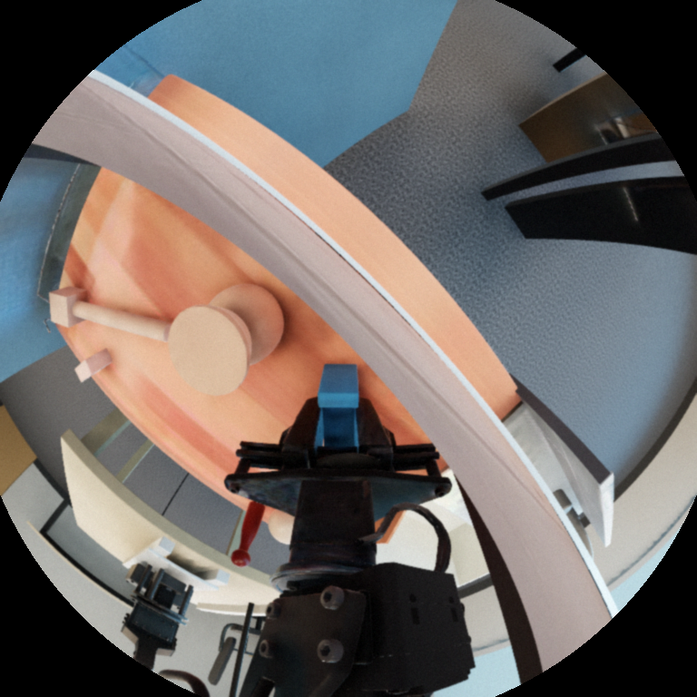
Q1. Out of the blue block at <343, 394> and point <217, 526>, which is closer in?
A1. The blue block at <343, 394>

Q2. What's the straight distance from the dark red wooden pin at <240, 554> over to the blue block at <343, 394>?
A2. Roughly 172mm

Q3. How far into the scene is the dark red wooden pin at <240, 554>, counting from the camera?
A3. Roughly 153mm

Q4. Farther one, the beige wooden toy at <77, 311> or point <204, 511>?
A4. Point <204, 511>

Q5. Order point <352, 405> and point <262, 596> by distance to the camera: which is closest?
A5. Point <352, 405>

